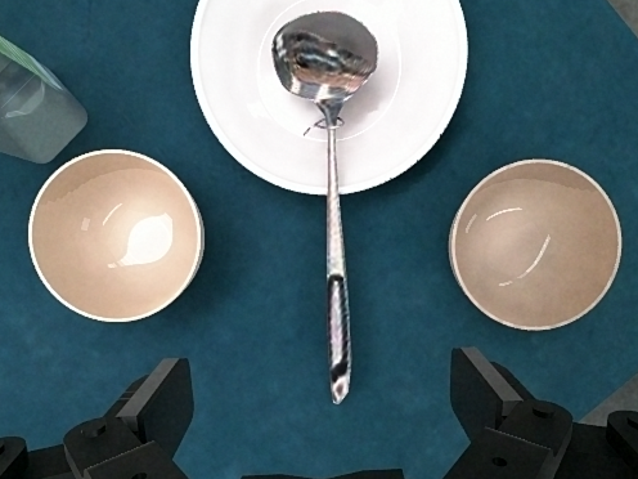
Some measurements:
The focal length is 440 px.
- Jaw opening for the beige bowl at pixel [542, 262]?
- 11.6 centimetres.
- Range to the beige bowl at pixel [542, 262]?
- 35.7 centimetres.
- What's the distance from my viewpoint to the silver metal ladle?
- 34.8 centimetres.
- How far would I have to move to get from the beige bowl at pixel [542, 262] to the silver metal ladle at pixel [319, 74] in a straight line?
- 23.4 centimetres.
